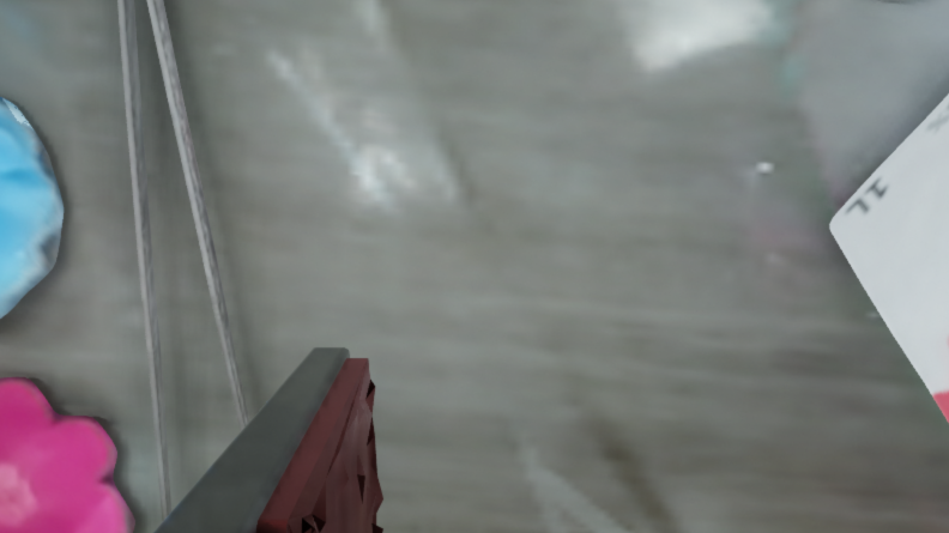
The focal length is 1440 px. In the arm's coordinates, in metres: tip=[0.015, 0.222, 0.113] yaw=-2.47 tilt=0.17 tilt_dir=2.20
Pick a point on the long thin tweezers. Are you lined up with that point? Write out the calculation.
Long thin tweezers: pixel (131, 71)
Spot straight below the gripper: (629, 105)
Gap right in the picture ≈ -0.086 m
Gap up in the picture ≈ 0.008 m
Picture right, in the arm's axes = (cos(yaw), sin(yaw)) = (cos(-2.47), sin(-2.47)) = (-0.783, -0.622)
Picture up, in the arm's axes = (-sin(yaw), cos(yaw)) = (0.622, -0.783)
Move = gap right × picture right + gap up × picture up = -0.086 × (-0.783, -0.622) + 0.008 × (0.622, -0.783) = (0.072, 0.047) m
Target = tip + move = (0.015, 0.222) + (0.072, 0.047) = (0.087, 0.269) m
Length of the move = √(0.072² + 0.047²) = 0.086 m
Lined up (within 0.02 m)? 0.086 ≥ 0.02, so no
